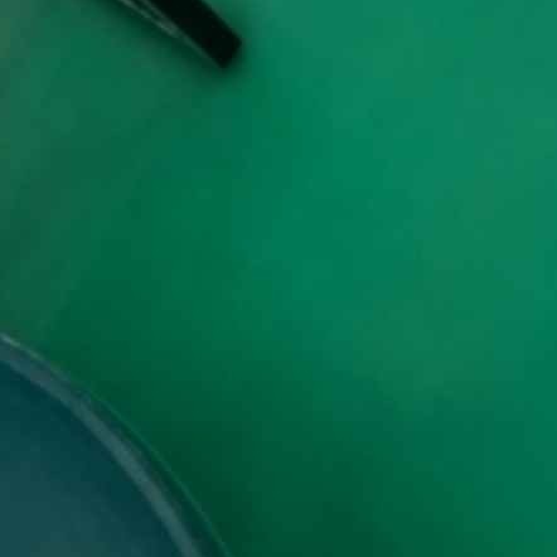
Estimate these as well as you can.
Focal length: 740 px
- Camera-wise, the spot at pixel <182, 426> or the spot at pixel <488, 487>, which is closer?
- The nearer one is the spot at pixel <488, 487>.
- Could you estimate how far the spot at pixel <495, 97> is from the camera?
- That's 7.5 inches.
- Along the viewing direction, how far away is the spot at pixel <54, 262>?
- 9.7 inches or so.
